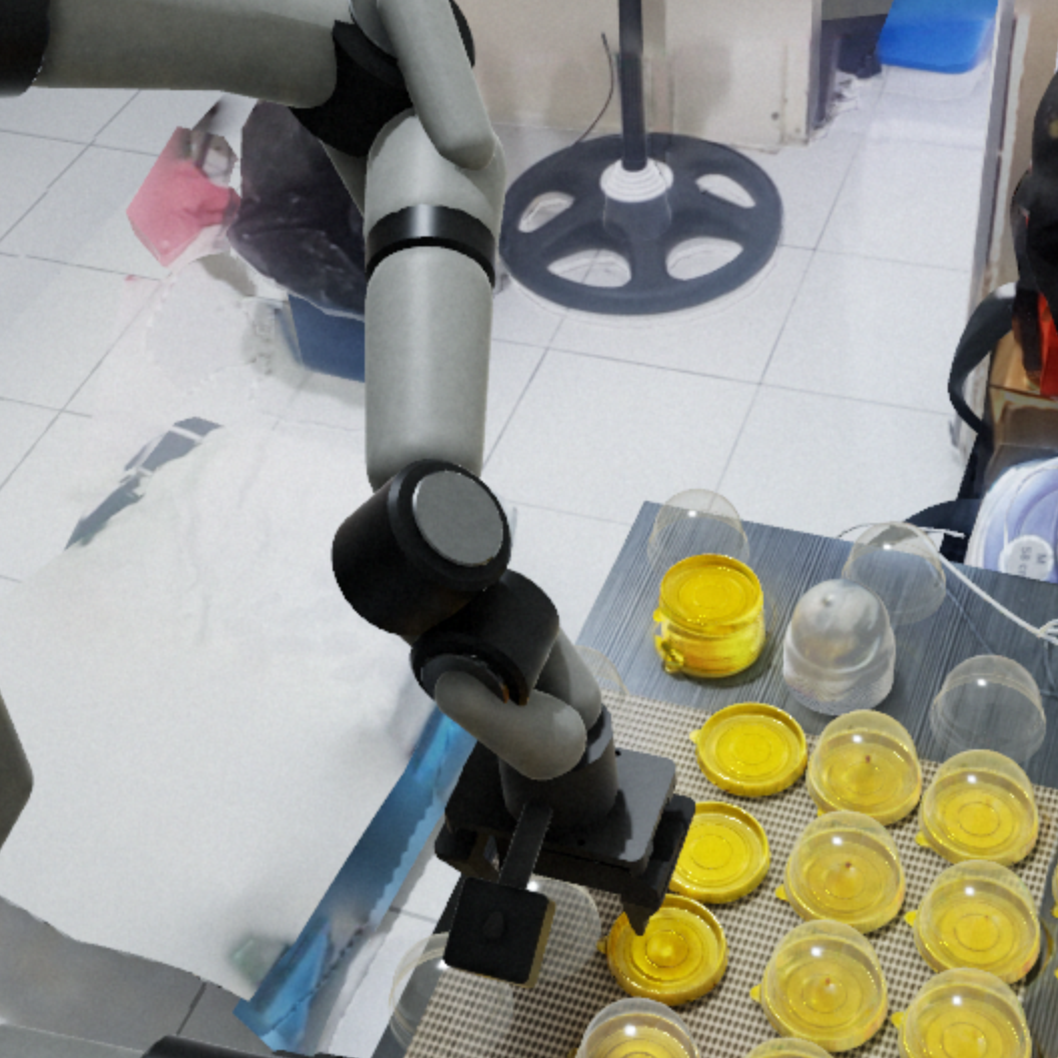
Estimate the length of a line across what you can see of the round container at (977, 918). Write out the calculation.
Real size ≈ 6.6 cm
Endpoints: (917, 910), (1039, 928)
Apparent size = √((1039 − 917)² + (928 − 910)²) = 123 px
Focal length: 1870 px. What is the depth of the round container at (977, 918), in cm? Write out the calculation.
Distance = focal length × real size ÷ apparent size = 1870 × 6.6 ÷ 123 = 100.3 cm
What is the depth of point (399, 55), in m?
0.919
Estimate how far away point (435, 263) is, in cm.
87.9
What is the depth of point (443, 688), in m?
0.834
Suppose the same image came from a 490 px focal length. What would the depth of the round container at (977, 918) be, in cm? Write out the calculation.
Distance = focal length × real size ÷ apparent size = 490 × 6.6 ÷ 123 = 26.3 cm
